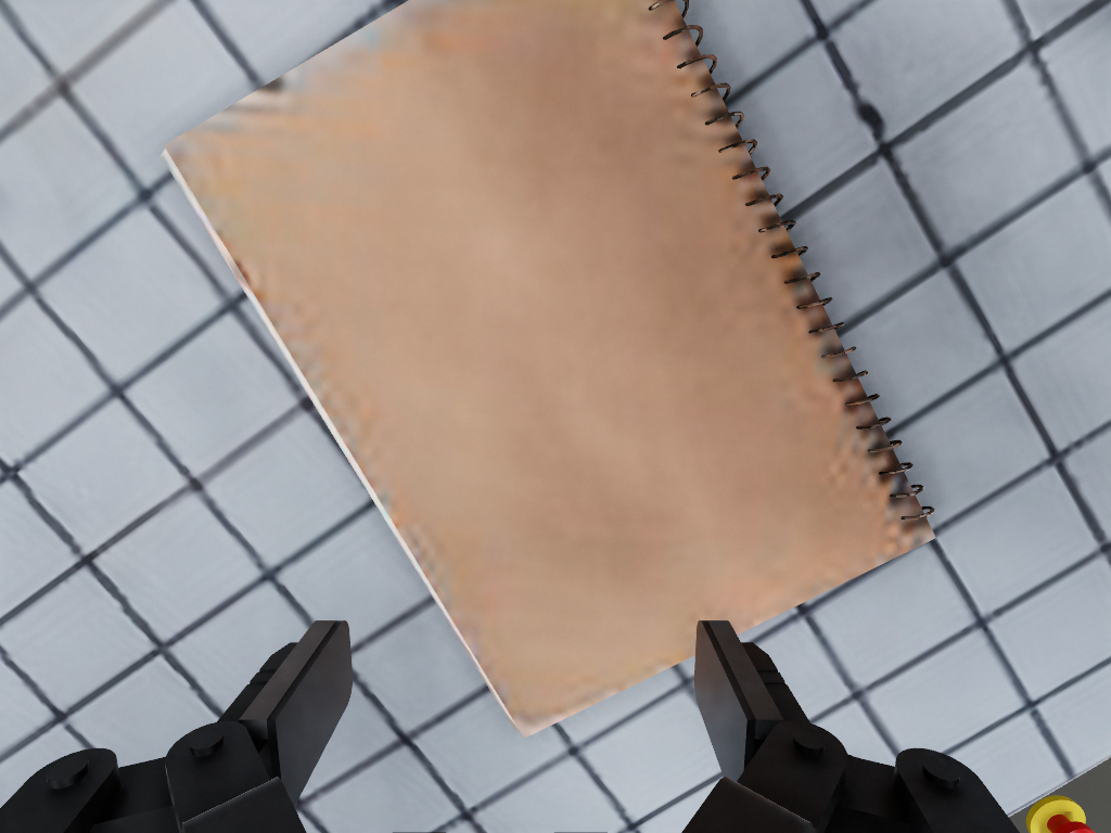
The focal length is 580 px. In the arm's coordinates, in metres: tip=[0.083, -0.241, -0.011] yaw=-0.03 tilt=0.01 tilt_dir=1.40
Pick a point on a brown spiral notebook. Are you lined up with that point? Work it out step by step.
Brown spiral notebook: pixel (475, 372)
Where the gripper would land: (530, 574)
Error right in the picture ≈ -0.016 m
Error up in the picture ≈ 0.066 m
Picture right, in the arm's axes = (cos(yaw), sin(yaw)) = (cos(-0.03), sin(-0.03)) = (1.000, -0.030)
Picture up, in the arm's axes = (-sin(yaw), cos(yaw)) = (0.030, 1.000)
Move = error right · picture right + error up · picture up = -0.016 · (1.000, -0.030) + 0.066 · (0.030, 1.000) = (-0.014, 0.066) m
Goal = tip + move = (0.083, -0.241) + (-0.014, 0.066) = (0.069, -0.175) m
Distance to move = √((-0.014)² + 0.066²) = 0.067 m
Lined up (within 0.02 m)? 0.067 ≥ 0.02, so no
